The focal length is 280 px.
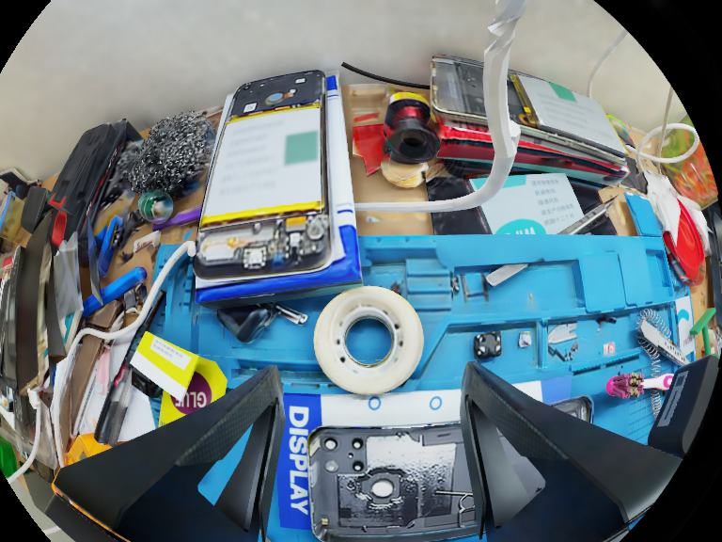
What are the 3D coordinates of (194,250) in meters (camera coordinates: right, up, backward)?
(-0.086, 0.010, -0.129)

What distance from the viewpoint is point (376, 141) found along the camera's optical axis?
0.184 m

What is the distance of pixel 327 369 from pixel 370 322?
36mm

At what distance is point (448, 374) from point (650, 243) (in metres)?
0.207

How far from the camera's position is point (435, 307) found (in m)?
0.142

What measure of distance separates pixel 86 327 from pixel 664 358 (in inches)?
18.60

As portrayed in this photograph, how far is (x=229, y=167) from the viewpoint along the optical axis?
14.5cm

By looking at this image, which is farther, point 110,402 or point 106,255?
point 106,255

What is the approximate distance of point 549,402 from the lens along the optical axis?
0.127 metres

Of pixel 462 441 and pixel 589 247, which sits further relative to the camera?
pixel 589 247

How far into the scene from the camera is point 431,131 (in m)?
0.152

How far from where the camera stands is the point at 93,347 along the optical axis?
14.2cm

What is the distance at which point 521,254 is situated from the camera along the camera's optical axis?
0.148 metres

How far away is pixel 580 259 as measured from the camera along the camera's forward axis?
0.146 meters

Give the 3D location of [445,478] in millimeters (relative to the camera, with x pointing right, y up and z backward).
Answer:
(45, -110, -118)

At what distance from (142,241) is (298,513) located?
21.4 centimetres

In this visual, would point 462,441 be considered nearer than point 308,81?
Yes
